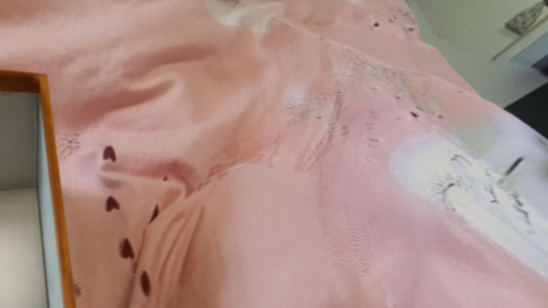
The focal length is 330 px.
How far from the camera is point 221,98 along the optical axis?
36.5 cm

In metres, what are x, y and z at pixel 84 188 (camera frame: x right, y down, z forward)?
(-0.143, 0.026, 0.255)

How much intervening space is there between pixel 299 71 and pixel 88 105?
280 mm

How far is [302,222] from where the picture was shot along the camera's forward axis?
24.3cm

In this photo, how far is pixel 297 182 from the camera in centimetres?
27.9

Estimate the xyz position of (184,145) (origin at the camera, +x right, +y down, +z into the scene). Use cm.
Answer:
(-8.0, -0.8, 29.8)

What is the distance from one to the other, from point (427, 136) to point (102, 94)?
1.023ft

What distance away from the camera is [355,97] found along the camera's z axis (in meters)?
0.42

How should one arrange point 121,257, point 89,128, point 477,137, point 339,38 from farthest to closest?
point 339,38, point 477,137, point 89,128, point 121,257

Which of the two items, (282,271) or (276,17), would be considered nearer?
(282,271)

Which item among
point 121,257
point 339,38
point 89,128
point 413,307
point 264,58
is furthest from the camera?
point 339,38

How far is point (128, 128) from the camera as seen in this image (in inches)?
11.74

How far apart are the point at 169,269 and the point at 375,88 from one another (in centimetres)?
33.7

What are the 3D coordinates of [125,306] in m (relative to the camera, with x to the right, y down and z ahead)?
(-0.101, 0.104, 0.229)

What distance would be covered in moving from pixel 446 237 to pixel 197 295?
0.610 feet

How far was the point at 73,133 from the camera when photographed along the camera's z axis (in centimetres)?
27.1

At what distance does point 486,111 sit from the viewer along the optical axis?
354 millimetres

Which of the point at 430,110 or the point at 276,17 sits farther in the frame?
the point at 276,17

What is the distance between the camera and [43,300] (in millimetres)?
206

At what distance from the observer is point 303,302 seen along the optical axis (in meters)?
0.20

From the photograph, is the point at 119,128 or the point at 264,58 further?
the point at 264,58

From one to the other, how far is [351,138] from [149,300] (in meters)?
0.24

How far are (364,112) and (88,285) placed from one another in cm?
32.5
